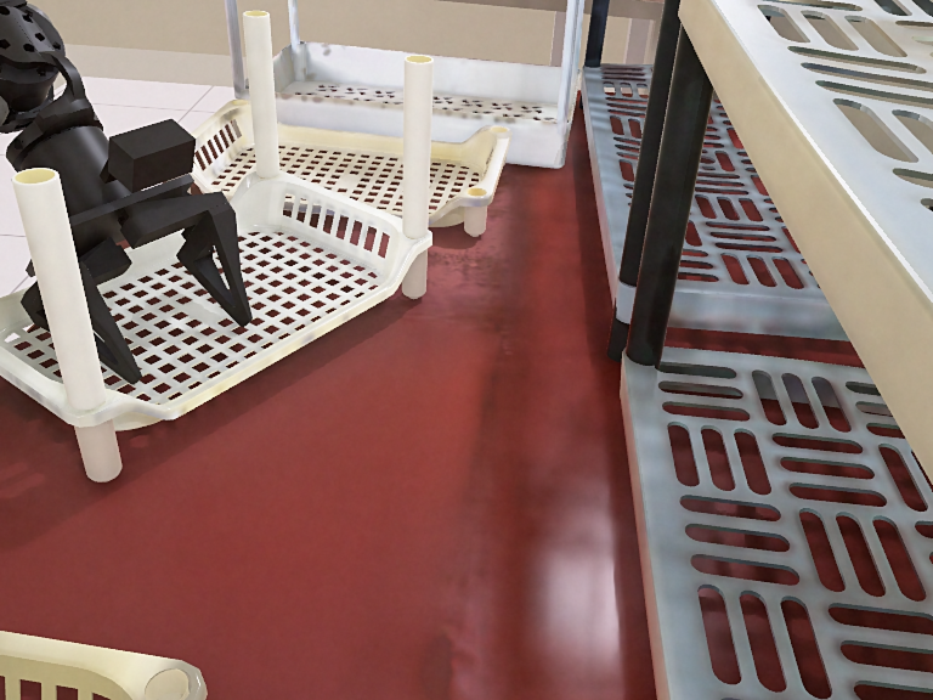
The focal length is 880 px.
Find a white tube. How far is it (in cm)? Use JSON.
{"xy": [35, 210], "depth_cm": 40.1}
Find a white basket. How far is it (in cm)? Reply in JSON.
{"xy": [258, 198], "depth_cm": 73.1}
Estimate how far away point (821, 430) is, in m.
0.509
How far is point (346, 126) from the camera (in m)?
0.939
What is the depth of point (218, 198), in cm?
59.2
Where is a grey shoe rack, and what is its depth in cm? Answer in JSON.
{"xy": [799, 169], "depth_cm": 24.1}
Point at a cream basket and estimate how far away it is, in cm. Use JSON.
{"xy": [358, 147], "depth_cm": 92.9}
